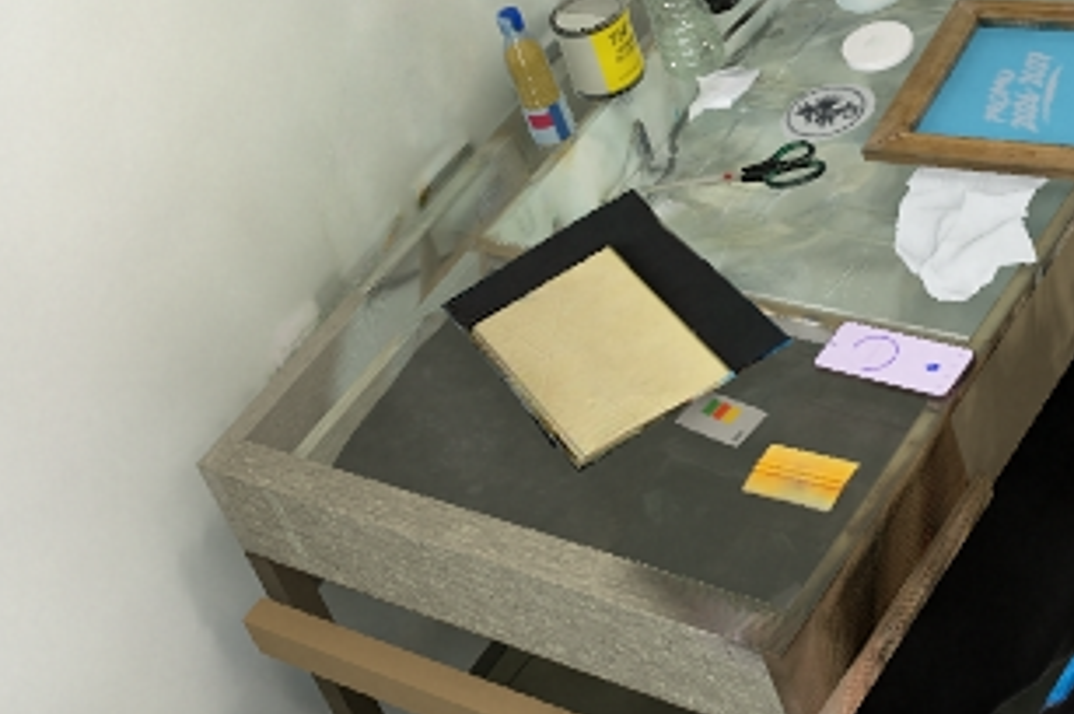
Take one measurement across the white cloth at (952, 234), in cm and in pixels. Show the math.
True span ≈ 14.7 cm
Endpoints: (899, 229), (1031, 242)
Apparent span = √((1031 - 899)² + (242 - 229)²) = 133 px
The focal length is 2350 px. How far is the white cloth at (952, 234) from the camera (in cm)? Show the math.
Depth = focal length × true span / apparent span = 2350 × 14.7 / 133 = 259.7 cm
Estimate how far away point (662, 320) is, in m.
2.608
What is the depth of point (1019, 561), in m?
2.827
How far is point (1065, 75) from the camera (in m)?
2.706
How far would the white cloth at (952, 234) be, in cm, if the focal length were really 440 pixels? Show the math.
Depth = focal length × true span / apparent span = 440 × 14.7 / 133 = 48.6 cm
